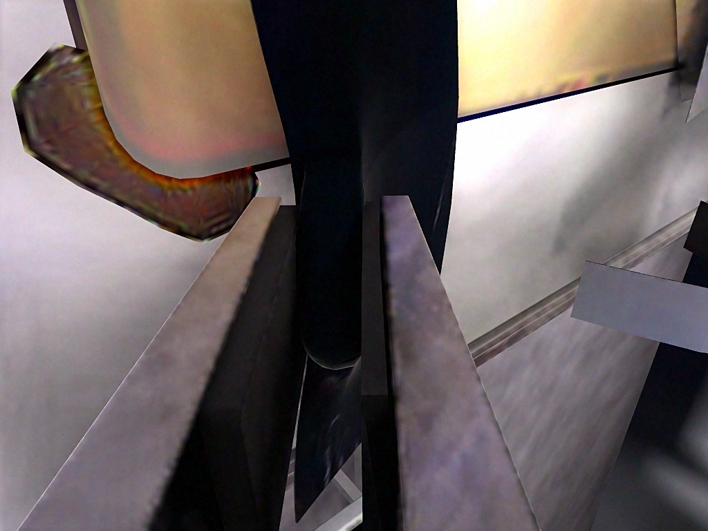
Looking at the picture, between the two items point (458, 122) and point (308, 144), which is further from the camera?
point (458, 122)

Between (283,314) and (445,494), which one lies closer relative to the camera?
(445,494)

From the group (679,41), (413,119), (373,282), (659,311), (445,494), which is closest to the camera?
(445,494)

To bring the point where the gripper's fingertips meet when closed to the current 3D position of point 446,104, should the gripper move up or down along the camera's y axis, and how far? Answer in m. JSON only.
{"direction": "up", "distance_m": 0.038}

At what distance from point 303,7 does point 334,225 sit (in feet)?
0.094

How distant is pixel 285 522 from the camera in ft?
4.742

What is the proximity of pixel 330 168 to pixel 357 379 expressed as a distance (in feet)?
0.187

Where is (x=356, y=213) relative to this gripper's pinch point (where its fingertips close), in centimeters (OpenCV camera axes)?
(0.4, -0.8, -1.2)

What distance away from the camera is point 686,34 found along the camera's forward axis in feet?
0.581

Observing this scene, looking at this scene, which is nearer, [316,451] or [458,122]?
[316,451]

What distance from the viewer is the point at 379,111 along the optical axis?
0.081 m

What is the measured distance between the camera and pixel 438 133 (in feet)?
0.367

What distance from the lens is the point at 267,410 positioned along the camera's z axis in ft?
0.150

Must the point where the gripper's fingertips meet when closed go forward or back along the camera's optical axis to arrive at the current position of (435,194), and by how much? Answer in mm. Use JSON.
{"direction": "forward", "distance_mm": 43}

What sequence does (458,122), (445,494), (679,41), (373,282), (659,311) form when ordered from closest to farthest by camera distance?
(445,494), (373,282), (458,122), (659,311), (679,41)

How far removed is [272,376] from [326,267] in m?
0.018

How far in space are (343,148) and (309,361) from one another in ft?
0.123

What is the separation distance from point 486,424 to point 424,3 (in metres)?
0.087

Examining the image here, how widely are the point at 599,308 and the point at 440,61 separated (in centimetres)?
10.3

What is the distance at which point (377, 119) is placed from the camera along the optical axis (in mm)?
79

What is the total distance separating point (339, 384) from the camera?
3.77 inches

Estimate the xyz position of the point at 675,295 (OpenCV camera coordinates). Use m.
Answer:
(0.098, 0.009, 0.149)

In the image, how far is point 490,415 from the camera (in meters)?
0.034

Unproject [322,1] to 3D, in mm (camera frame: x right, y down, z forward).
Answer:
(-4, -35, 66)

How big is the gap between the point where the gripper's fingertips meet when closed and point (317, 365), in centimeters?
2.1

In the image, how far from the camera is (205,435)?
0.036 metres

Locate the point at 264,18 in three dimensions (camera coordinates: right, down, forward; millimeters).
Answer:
(-11, -30, 60)
